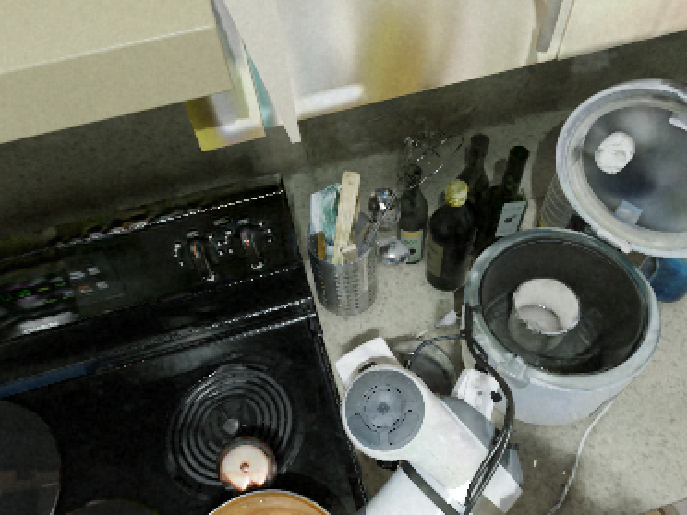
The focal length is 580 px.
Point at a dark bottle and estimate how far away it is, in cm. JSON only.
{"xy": [442, 240], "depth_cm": 96.0}
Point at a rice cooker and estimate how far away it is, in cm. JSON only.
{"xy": [638, 168], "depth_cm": 79.3}
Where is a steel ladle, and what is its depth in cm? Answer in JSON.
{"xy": [390, 253], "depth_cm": 92.2}
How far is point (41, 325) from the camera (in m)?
0.851
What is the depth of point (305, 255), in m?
1.126
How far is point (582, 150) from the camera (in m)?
0.832
